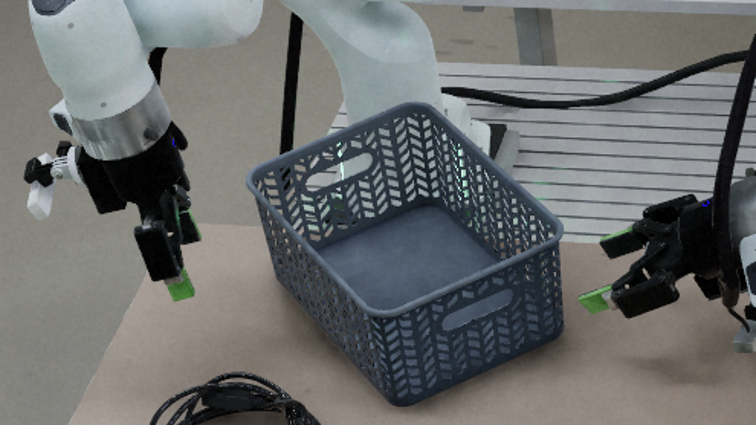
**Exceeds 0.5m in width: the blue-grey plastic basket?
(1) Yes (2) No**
2

